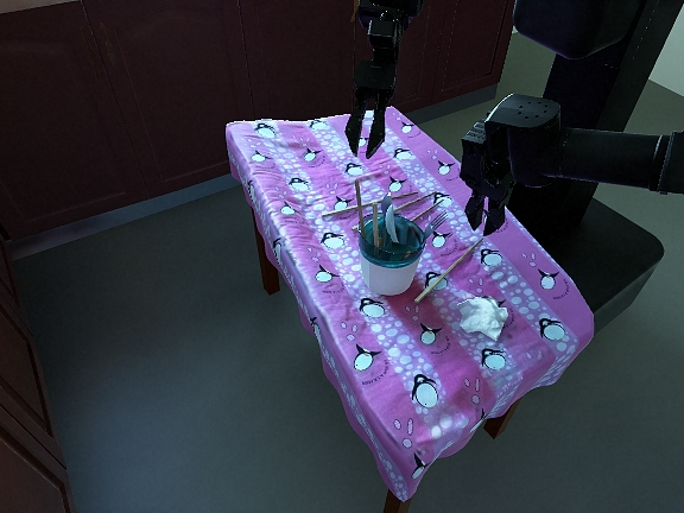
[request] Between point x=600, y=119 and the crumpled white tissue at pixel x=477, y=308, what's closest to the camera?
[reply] crumpled white tissue at pixel x=477, y=308
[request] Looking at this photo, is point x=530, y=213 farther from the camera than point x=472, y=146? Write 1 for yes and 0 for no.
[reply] 1
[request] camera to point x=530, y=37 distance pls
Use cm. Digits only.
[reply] 95.4
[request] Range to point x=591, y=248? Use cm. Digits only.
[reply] 138.4
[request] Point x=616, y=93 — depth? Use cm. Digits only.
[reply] 107.4
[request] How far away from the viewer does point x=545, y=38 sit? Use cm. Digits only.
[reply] 91.8
